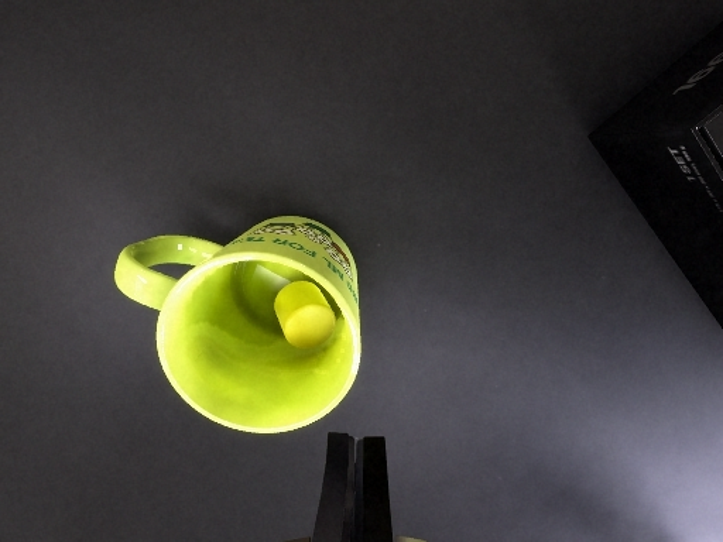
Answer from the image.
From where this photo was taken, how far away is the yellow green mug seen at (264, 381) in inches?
about 8.0 inches
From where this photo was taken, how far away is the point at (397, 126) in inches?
about 9.0 inches
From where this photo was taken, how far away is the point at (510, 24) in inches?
about 8.4 inches
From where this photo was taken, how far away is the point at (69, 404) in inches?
about 11.0 inches
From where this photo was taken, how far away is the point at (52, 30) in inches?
about 8.3 inches
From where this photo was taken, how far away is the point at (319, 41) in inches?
about 8.4 inches
